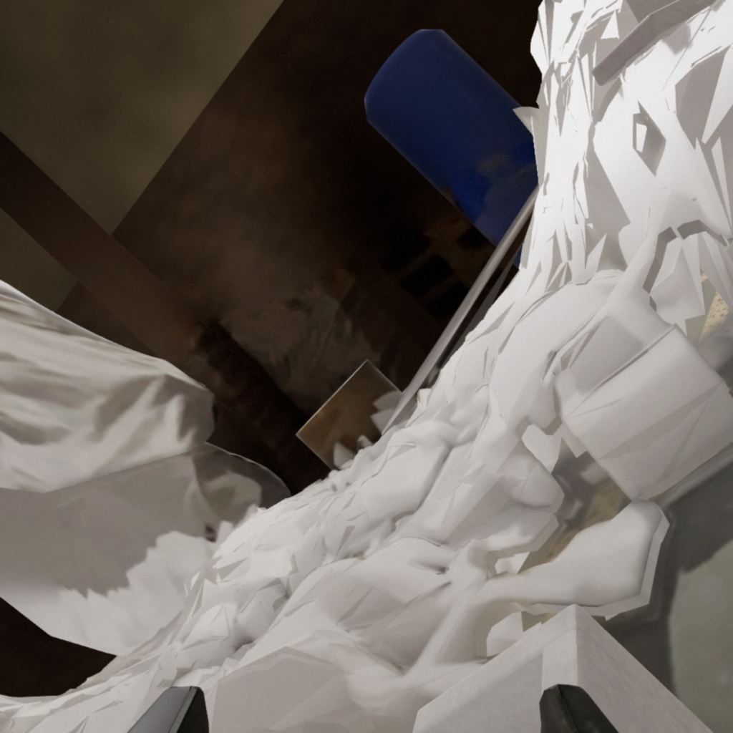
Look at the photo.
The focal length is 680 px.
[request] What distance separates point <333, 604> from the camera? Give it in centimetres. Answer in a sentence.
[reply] The distance from the camera to point <333, 604> is 55.8 centimeters.
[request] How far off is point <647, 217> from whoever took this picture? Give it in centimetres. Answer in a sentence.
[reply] From the viewpoint of this photo, point <647, 217> is 62.9 centimeters away.
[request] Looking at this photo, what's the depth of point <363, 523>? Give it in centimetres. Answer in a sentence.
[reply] By my estimate, point <363, 523> is 111.2 centimeters from the camera.
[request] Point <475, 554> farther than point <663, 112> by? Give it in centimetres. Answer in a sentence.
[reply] From the camera, point <475, 554> is more distant than point <663, 112> by 11.9 centimeters.
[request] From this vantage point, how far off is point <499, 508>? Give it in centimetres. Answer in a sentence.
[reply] Seen from the camera, point <499, 508> lies at a depth of 78.3 centimeters.
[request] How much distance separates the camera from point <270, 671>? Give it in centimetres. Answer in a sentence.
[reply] Measured from the camera, point <270, 671> is 41.1 centimeters away.
